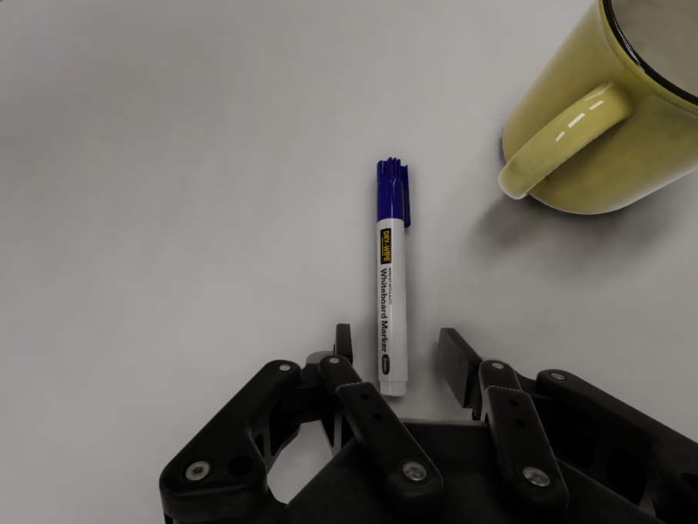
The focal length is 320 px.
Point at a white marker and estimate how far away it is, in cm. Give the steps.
Pixel: (393, 245)
Edge pixels: (391, 218), (393, 396)
Size in the image = sqrt((393 - 391)**2 + (396 - 218)**2) = 178 px
True size ~ 9.3 cm
Depth = focal length * true size / size in the image = 320 * 9.3 / 178 = 16.7 cm
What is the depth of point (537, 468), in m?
0.070
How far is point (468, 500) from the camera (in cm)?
7.0
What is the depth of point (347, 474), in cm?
7.6
